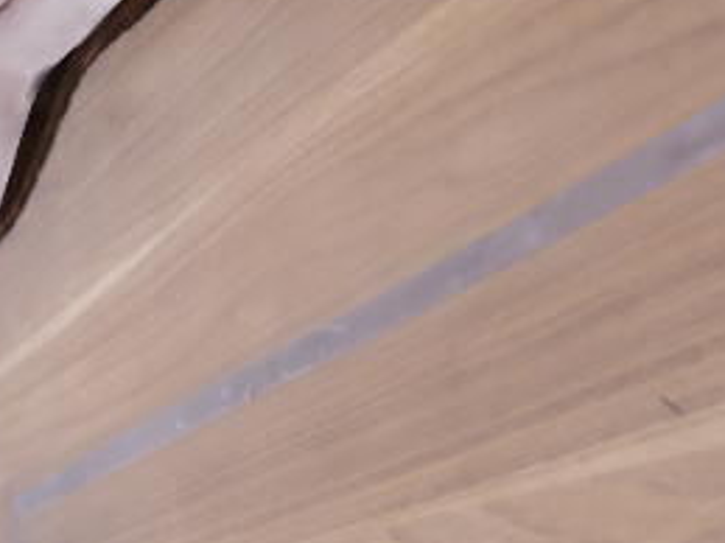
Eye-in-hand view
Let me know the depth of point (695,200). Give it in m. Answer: I'd say 0.332 m.
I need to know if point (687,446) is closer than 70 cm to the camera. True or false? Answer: true
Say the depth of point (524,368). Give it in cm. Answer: That's 38.8 cm.
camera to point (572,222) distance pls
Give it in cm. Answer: Close to 37.5 cm.
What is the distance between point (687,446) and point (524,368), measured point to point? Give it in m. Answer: 0.074 m
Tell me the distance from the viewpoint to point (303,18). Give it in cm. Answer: It's roughly 53.9 cm from the lens.
